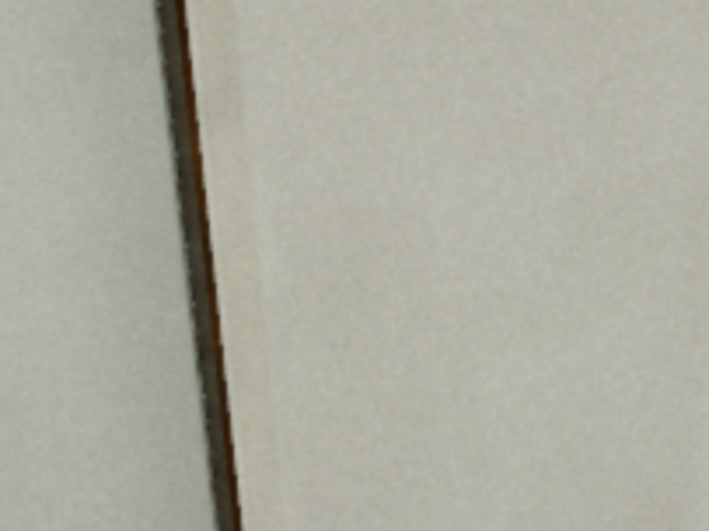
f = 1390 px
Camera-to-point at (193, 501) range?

Roughly 13.7 cm.

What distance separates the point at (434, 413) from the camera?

Depth: 13.6 cm.

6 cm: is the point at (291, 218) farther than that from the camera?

yes

